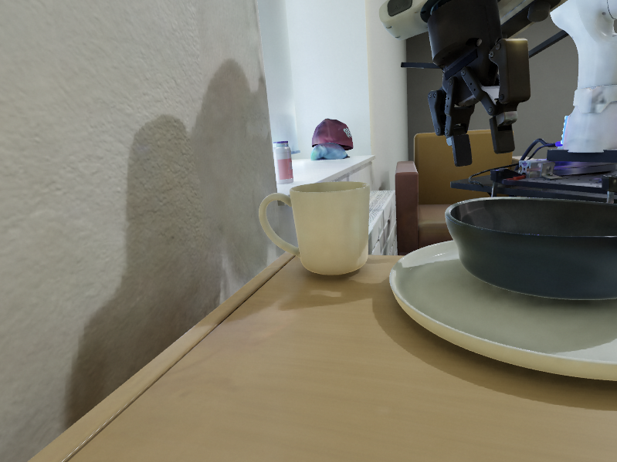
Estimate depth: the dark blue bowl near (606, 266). 245 mm
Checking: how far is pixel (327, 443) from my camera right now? 190 mm
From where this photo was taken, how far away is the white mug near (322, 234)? 390 mm
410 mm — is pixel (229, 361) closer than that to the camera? yes
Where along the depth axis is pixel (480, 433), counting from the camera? 186 mm
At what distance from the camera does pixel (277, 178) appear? 927 mm
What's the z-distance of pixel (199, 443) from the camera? 199 mm
